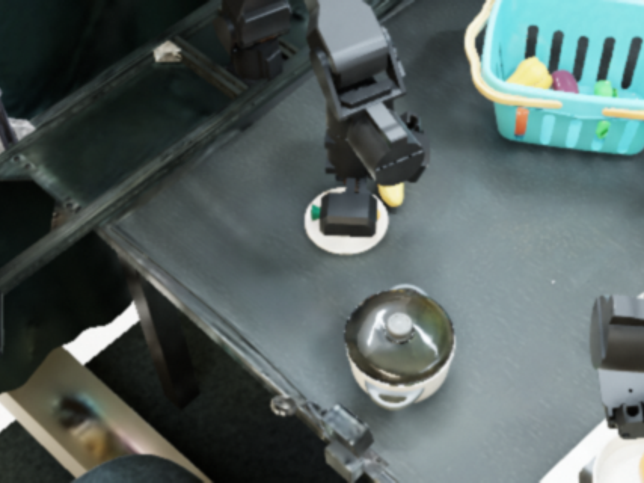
- depth reading for the round pot at 412,394: 1.093 m
- the pot lid at 374,343 depth value: 1.106 m
- distant one of the spot at 373,133, the yellow pepper at 533,73: the yellow pepper at 533,73
- depth order the spot at 325,471 vs the spot at 225,101 - farther: the spot at 325,471
- the spot at 549,409 distance from viewpoint: 1.130 m
- the spot at 276,132/the spot at 397,352 farther from lens: the spot at 276,132
- distance between the yellow pepper at 533,73 and the spot at 325,471: 0.881 m
- estimated 3D distance, the round pot at 412,394 to the pot lid at 374,343: 0.065 m
